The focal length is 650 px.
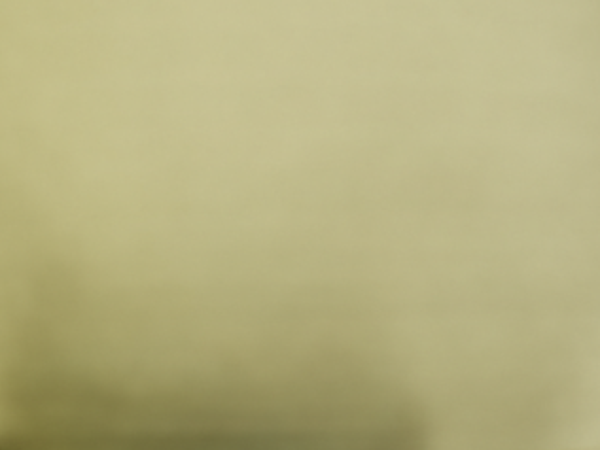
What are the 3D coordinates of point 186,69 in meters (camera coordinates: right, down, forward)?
(-0.025, -0.036, 0.146)

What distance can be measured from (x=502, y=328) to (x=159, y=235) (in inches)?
3.62

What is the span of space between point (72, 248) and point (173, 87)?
45 millimetres

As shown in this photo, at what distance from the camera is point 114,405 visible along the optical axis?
0.16 m

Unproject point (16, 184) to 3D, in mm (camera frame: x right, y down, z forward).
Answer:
(-66, -11, 144)

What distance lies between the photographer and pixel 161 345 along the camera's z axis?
6.11 inches

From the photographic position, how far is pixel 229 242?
0.504 ft

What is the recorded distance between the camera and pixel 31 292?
0.487 feet

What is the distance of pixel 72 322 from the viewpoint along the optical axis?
0.496 feet

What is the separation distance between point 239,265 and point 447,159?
0.188 feet

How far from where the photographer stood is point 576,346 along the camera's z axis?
0.17 metres

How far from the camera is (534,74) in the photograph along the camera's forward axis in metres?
0.16

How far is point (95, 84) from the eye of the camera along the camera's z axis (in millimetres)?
144

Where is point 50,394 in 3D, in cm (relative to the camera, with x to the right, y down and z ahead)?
(-6.3, 4.2, 15.3)

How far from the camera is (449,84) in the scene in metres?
0.15
